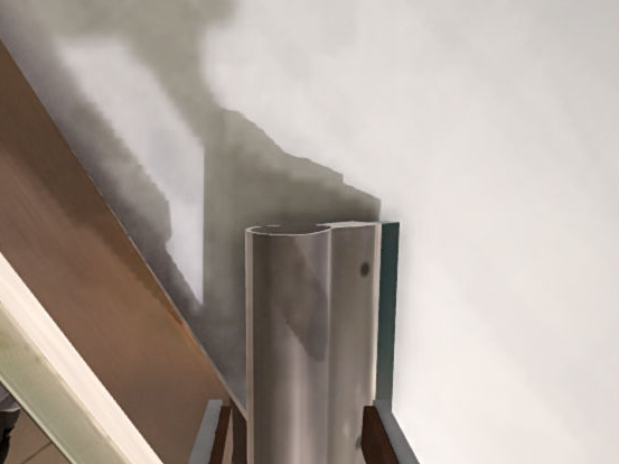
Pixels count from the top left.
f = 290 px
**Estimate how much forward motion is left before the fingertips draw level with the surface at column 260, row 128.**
6cm

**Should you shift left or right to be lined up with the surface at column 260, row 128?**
Left

